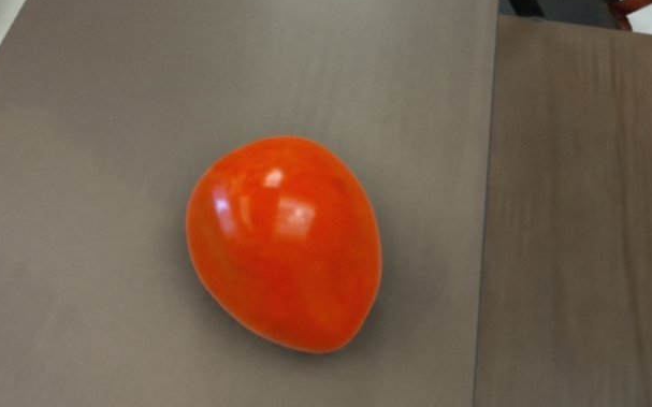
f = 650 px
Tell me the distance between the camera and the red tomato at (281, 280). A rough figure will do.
13 centimetres

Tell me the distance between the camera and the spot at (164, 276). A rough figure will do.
16 centimetres

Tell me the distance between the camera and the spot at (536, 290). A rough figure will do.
30 centimetres

